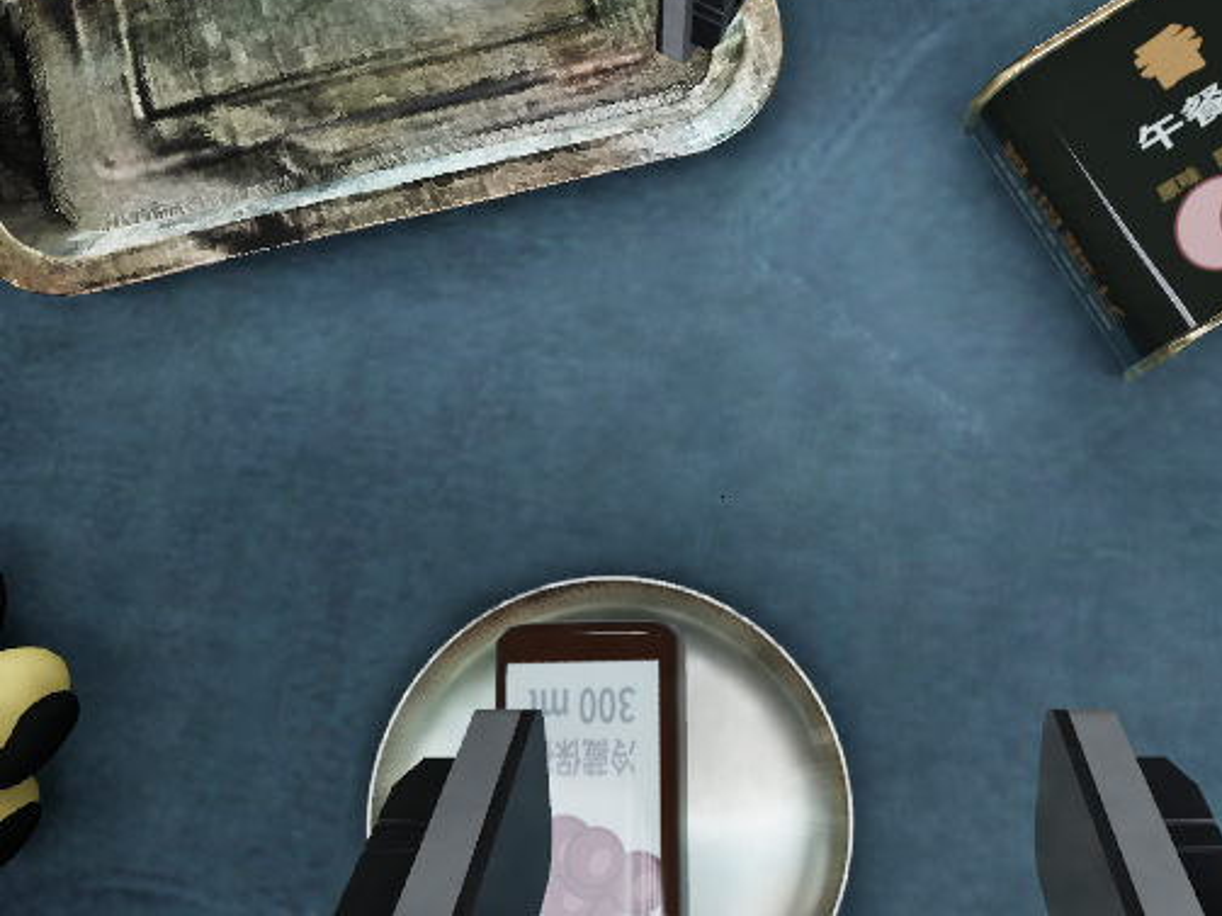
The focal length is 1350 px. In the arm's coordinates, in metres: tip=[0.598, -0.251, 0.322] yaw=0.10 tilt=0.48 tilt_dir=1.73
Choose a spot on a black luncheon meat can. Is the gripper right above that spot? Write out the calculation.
Black luncheon meat can: at (1152, 171)
Going straight down, the gripper lands at: (809, 654)
Offset right in the picture ≈ 0.093 m
Offset up in the picture ≈ 0.132 m
Picture right, in the arm's axes = (cos(yaw), sin(yaw)) = (cos(0.10), sin(0.10)) = (0.995, 0.100)
Picture up, in the arm's axes = (-sin(yaw), cos(yaw)) = (-0.100, 0.995)
Move = offset right · picture right + offset up · picture up = 0.093 · (0.995, 0.100) + 0.132 · (-0.100, 0.995) = (0.079, 0.141) m
Goal = tip + move = (0.598, -0.251) + (0.079, 0.141) = (0.677, -0.110) m
Distance to move = √(0.079² + 0.141²) = 0.162 m
Lined up (within 0.02 m)? 0.162 ≥ 0.02, so no
